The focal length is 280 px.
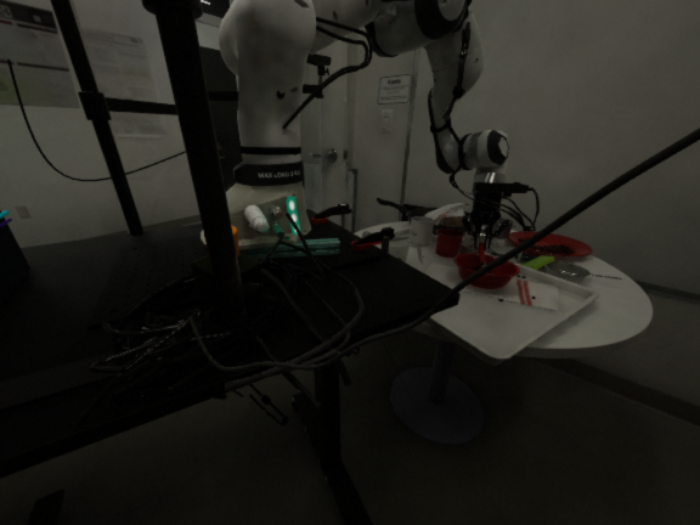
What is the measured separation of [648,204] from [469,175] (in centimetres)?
65.2

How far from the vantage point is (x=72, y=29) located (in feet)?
1.59

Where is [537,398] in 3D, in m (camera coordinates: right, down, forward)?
(0.860, 0.626, 1.376)

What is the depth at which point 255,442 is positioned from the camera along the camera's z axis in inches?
43.27

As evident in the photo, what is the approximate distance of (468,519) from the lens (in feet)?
3.06

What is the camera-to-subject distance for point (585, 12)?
1.06 m

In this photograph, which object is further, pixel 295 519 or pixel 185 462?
pixel 185 462

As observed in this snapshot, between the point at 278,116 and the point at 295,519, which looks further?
the point at 295,519

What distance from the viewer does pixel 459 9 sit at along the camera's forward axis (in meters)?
0.52

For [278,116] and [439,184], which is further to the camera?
[439,184]

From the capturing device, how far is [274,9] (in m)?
0.35

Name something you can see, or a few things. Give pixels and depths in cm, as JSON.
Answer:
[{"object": "red plate", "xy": [577, 247], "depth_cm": 109.1}, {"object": "white tray", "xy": [492, 340], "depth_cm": 60.8}, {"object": "white towel", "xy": [540, 292], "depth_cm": 79.1}]

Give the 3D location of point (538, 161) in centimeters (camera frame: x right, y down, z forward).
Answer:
(80.8, -44.6, 128.2)

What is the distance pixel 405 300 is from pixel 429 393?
103.3 centimetres

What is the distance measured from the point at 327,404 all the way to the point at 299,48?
0.84 meters

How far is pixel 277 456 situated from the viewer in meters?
1.06

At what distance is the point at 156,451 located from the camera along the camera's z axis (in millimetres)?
1043

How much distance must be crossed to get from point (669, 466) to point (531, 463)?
50.5 centimetres
